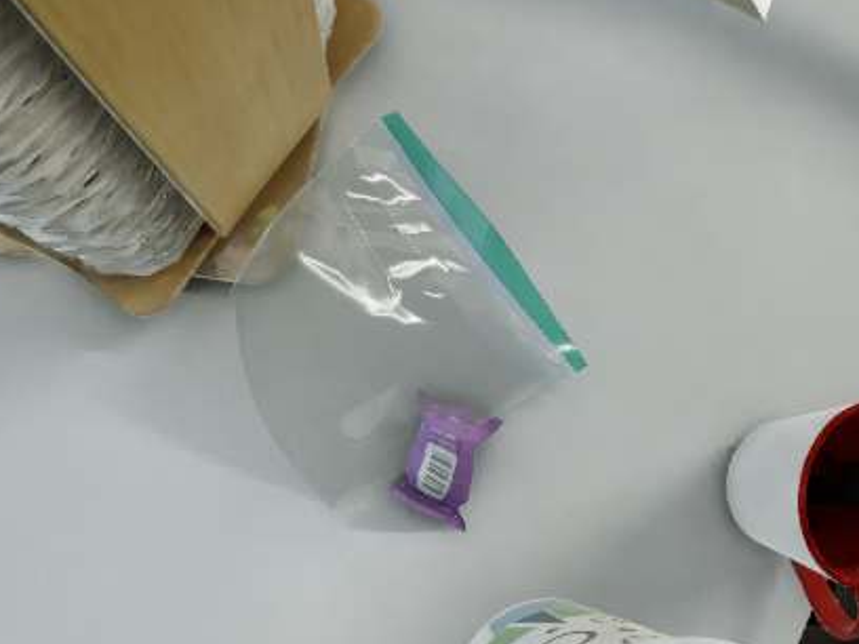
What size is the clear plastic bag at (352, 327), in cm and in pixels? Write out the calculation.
Actual size ≈ 15.4 cm
Edges: (250, 396), (496, 232)
Size in pixels = √((496 - 250)² + (396 - 232)²) = 296 px
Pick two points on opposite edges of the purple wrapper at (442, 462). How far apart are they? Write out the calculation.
Actual size ≈ 5.3 cm
Edges: (425, 513), (459, 417)
Size in pixels = √((459 - 425)² + (513 - 417)²) = 102 px
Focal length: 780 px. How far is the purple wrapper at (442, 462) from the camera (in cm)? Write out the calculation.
Distance = focal length × actual size / size in pixels = 780 × 5.3 / 102 = 40.5 cm
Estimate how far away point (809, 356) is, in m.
0.44
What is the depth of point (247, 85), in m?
0.29
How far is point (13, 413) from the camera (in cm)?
39.4
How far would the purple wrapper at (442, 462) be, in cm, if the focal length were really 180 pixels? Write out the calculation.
Distance = focal length × actual size / size in pixels = 180 × 5.3 / 102 = 9.4 cm
